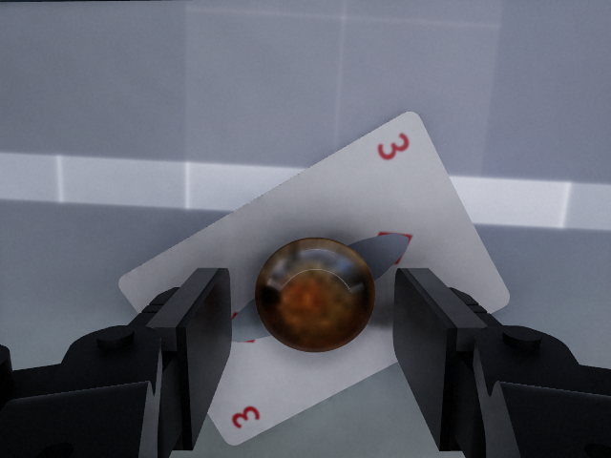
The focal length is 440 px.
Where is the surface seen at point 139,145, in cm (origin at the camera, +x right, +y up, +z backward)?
(-4.1, 2.1, -11.0)

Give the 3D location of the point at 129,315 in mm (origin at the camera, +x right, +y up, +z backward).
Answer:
(-47, -23, -119)

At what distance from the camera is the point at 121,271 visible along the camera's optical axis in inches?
4.58

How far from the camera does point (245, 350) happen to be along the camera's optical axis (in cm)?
12.1

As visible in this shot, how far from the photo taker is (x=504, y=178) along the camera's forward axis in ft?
0.367

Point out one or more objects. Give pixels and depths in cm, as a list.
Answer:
- glossy amber-brown disc (325, 296): 10.6 cm

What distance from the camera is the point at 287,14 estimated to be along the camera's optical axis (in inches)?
4.10

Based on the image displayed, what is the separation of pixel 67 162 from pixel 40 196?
1.1cm

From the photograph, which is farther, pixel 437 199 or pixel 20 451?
pixel 437 199

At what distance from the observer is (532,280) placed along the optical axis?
117mm

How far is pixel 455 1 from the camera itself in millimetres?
104

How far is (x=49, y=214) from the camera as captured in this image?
113 mm

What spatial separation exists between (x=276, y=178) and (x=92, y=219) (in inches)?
1.90

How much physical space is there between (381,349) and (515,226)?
4.7 cm

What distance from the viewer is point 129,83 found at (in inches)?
4.21

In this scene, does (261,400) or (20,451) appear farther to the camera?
(261,400)

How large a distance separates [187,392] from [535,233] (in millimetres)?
93
